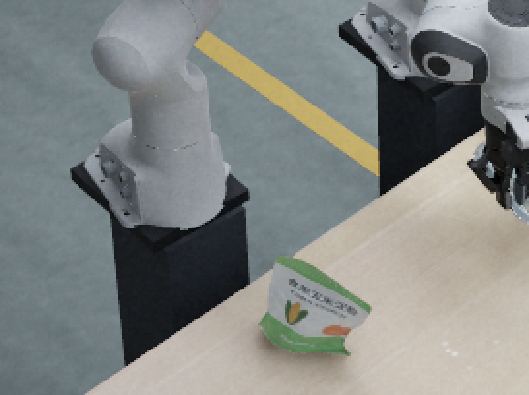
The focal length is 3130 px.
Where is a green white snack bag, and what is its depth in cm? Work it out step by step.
Position in the image: (291, 318)
Edges: (269, 293), (348, 333)
Span in the image = √((348 − 269)² + (333 − 293)²) = 89 px
True span ≈ 12.1 cm
Depth = focal length × true span ÷ span in the image = 3130 × 12.1 ÷ 89 = 425.5 cm
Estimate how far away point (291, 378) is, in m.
4.26
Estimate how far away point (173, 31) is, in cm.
422.7
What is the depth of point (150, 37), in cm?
420.0
